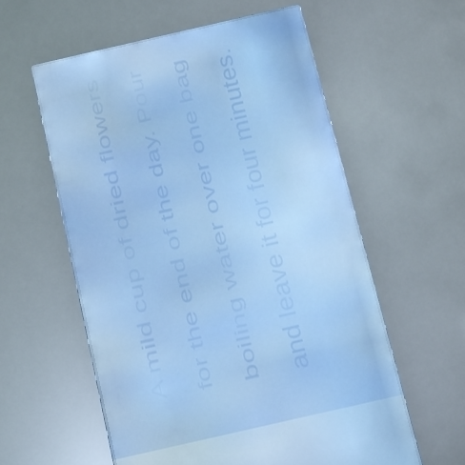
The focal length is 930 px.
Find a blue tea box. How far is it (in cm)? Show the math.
Location: (244, 299)
Edges: (79, 298), (361, 234)
Span in pixels = √((361 − 79)² + (298 − 234)²) = 289 px
Real span ≈ 6.7 cm
Depth = focal length × real span ÷ span in pixels = 930 × 6.7 ÷ 289 = 21.6 cm
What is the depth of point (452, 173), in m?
0.30
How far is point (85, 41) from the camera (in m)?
0.31
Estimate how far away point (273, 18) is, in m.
0.23
